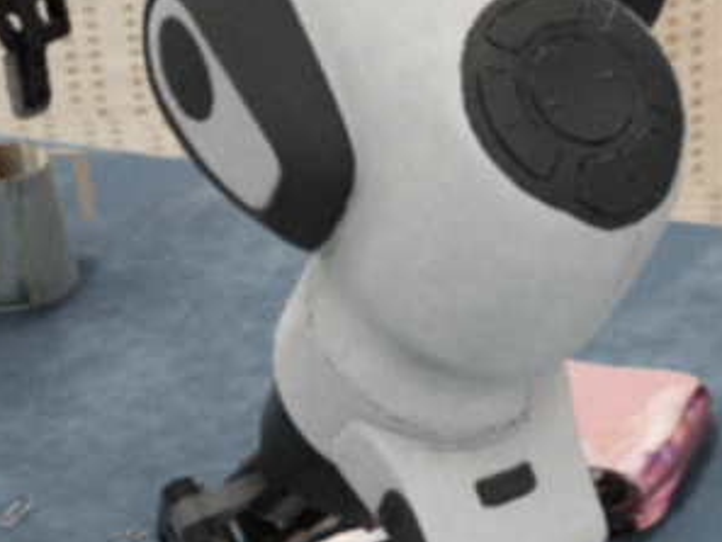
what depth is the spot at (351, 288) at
651 mm.
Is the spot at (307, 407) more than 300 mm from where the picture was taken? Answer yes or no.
Yes.
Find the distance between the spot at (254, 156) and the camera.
635 mm.
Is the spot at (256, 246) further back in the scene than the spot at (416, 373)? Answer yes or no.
Yes.
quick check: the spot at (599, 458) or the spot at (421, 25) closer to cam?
The spot at (421, 25).
